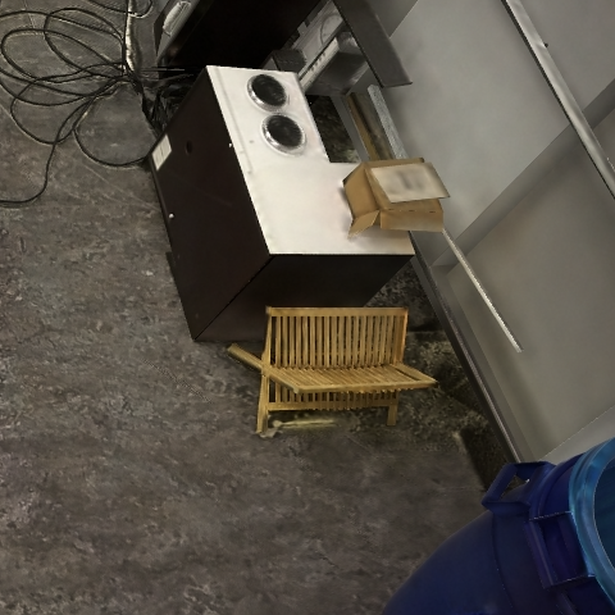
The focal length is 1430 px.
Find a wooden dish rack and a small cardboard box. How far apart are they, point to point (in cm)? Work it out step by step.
Wooden dish rack: at (333, 364), depth ≈ 392.2 cm
Small cardboard box: at (400, 185), depth ≈ 375.0 cm
Gap in the image plane ≈ 49.9 cm
Depth gap = 392.2 - 375.0 = 17.2 cm
Straight-line distance = √(gap in the image plane² + depth gap²) = √(49.9² + 17.2²) = 52.8 cm
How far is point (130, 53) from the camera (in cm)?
444.8
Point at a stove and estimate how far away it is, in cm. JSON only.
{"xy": [219, 169], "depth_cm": 380.8}
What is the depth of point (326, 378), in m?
3.814
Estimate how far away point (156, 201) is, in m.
4.156
